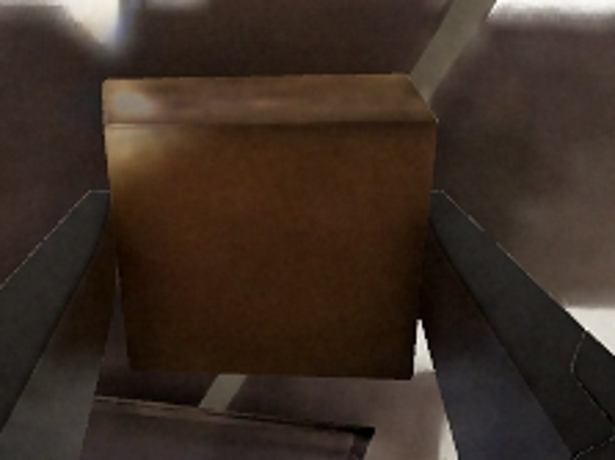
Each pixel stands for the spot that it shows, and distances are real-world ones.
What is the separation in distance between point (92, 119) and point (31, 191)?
2.1 centimetres

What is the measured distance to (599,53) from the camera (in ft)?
0.496

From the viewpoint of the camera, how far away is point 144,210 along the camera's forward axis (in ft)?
0.383

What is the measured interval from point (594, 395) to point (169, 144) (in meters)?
0.060

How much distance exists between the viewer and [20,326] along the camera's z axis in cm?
9.6

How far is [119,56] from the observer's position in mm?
145

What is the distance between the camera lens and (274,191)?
0.117 meters

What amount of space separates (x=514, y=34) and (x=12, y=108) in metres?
0.094

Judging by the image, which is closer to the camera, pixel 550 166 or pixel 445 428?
pixel 550 166

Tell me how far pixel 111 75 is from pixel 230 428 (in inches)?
3.40

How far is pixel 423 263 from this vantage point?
0.411 ft

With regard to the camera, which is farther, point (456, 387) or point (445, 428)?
point (445, 428)

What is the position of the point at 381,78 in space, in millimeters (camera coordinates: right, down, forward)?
(11, -23, 120)

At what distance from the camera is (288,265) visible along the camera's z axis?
124mm

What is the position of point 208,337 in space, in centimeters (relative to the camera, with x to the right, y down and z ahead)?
(-1.6, 1.7, 13.0)

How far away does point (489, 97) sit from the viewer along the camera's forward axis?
15.5 cm

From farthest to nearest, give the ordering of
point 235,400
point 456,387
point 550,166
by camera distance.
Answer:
point 235,400
point 550,166
point 456,387
